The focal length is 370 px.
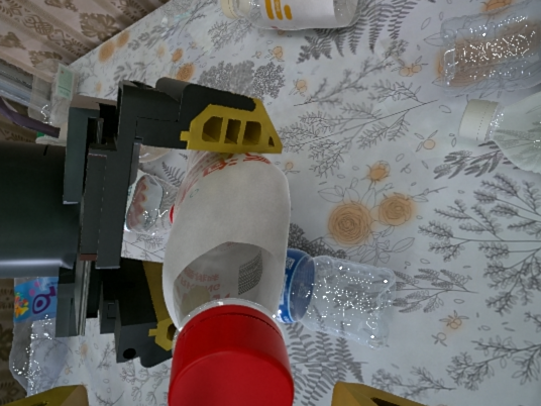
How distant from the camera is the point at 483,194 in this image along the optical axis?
312mm

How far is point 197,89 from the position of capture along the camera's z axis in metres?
0.134

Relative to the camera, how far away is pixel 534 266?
11.40 inches

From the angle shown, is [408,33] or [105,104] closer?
[105,104]

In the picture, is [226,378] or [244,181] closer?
[226,378]

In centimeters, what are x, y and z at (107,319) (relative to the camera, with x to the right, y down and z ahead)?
(-7.9, 5.6, 17.3)

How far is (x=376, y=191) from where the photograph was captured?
0.348 m

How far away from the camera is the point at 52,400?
0.229 feet

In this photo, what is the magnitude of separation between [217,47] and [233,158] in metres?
0.370

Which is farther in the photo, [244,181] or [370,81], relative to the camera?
[370,81]

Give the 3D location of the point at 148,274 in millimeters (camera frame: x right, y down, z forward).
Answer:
(-67, 39, 197)

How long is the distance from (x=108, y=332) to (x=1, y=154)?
98 mm

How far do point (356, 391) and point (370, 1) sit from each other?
0.407 meters

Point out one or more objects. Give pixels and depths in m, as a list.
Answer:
- white plastic bottle (210,260): 0.112 m

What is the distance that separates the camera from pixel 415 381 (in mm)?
307

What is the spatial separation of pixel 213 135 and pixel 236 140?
10 mm

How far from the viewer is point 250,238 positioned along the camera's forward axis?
0.387 feet

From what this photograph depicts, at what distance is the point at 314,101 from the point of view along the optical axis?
39.5cm
